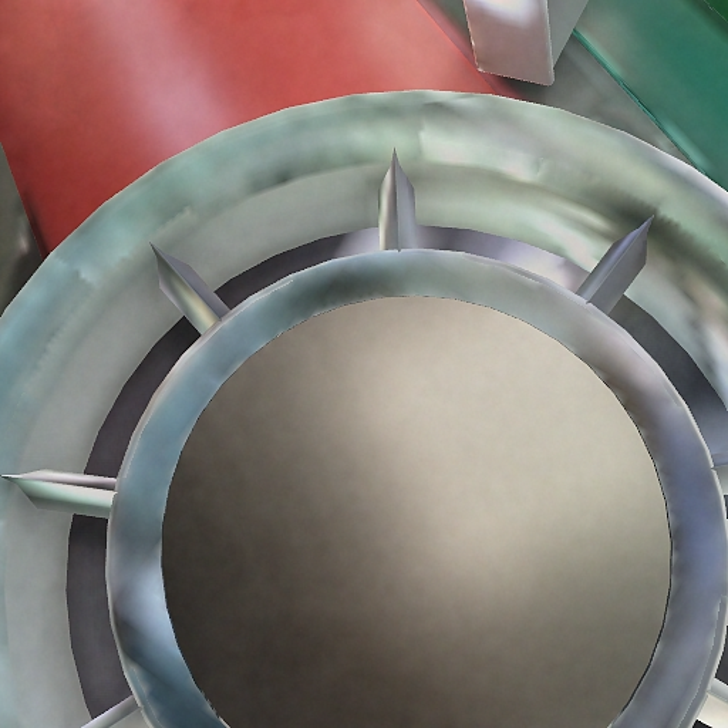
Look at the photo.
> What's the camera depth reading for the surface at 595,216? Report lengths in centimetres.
5.7
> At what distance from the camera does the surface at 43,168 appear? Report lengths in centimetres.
34.2
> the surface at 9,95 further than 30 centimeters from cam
Yes.
